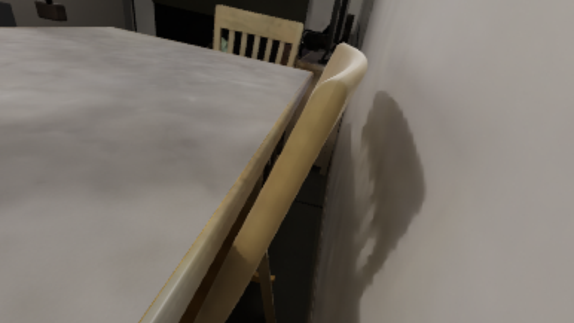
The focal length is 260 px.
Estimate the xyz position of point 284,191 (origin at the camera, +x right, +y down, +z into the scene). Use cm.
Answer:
(-0.1, 2.0, 18.4)

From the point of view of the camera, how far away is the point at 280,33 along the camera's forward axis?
1304 millimetres

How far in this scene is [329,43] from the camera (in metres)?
1.419

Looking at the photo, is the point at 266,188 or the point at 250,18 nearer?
the point at 266,188

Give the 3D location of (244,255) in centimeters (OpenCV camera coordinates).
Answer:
(-3.6, 8.1, 23.3)

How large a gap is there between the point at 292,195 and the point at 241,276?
0.114m

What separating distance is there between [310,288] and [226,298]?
0.863 meters

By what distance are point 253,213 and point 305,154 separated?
0.071m

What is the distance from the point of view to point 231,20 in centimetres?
131.5

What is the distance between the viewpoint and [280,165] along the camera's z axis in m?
0.175

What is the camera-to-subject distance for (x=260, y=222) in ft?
0.677

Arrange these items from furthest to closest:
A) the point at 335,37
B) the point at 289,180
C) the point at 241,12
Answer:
the point at 335,37, the point at 241,12, the point at 289,180

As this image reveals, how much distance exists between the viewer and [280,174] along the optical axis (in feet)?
0.583

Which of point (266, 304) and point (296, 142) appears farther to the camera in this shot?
point (266, 304)

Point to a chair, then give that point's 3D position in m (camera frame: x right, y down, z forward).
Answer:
[290,34], at (0.022, -0.620, 1.292)

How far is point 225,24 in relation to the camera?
131.8 cm

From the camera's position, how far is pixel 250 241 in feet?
0.728

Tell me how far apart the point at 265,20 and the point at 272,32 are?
0.066 m
